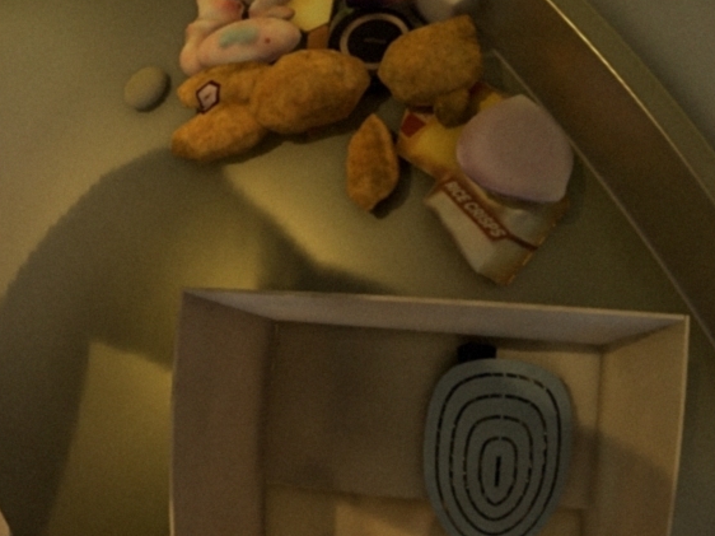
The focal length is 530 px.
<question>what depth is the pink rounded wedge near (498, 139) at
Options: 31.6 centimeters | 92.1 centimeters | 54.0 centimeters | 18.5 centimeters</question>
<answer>31.6 centimeters</answer>
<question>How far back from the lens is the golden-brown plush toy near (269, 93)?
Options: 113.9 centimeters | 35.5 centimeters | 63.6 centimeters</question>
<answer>35.5 centimeters</answer>
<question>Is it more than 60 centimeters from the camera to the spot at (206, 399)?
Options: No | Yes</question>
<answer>No</answer>
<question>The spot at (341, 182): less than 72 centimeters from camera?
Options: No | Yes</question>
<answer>Yes</answer>
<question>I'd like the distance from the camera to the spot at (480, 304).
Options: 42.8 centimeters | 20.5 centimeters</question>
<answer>20.5 centimeters</answer>
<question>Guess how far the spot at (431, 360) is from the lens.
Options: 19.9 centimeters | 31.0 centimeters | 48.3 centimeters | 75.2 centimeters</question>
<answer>31.0 centimeters</answer>
